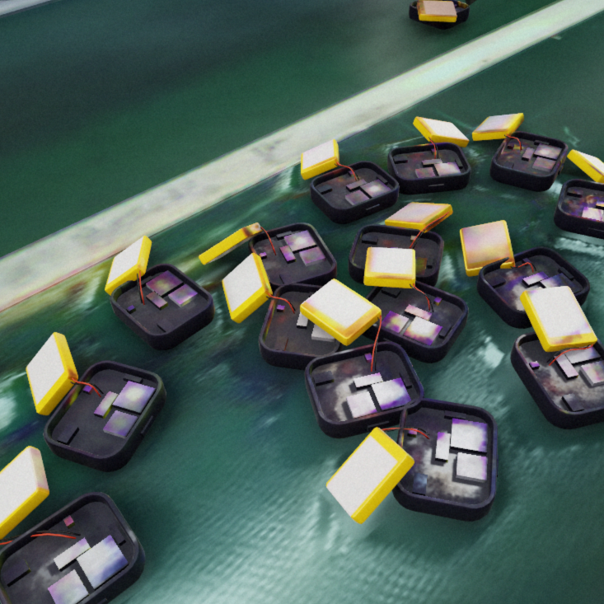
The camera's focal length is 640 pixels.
[request] For this image, determine the depth of the black circuit board case seen at [446, 7]. Use cm. Round it. Don't use digits.
[reply] Fifty-eight centimetres.
[request] From this vantage point, how far off is pixel [456, 14], in cm? Round it. Don't use digits.
[reply] Fifty-seven centimetres.
[request] What's the as-the-crow-flies distance from the black circuit board case seen at [446, 7] to pixel [116, 370], in cm? Round it. Don't use digits.
[reply] Forty-six centimetres.
[request] is the camera less than 64 centimetres away from pixel [37, 234]
[reply] Yes.
[request] I'd like the distance from the camera to pixel [502, 288]. Use cm. Round it. Don't use digits.
[reply] Thirty-four centimetres.
